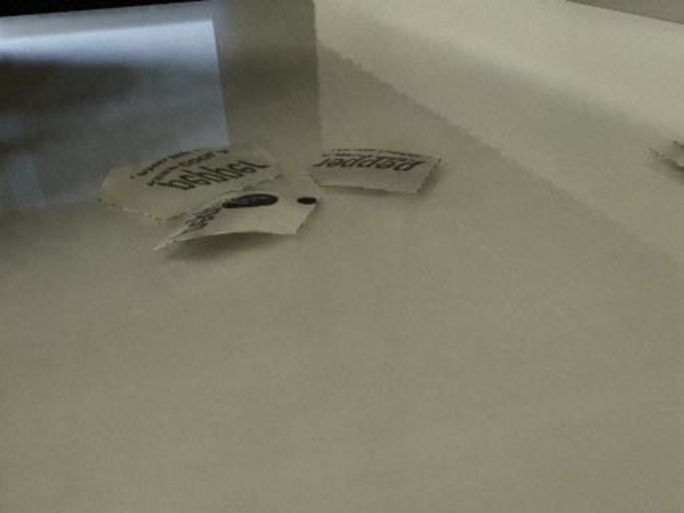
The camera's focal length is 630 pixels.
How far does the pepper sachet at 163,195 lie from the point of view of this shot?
127 mm
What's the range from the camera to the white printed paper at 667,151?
138 mm
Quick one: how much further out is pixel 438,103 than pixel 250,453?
113 mm
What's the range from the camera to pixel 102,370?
84 mm
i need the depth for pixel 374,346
86 mm
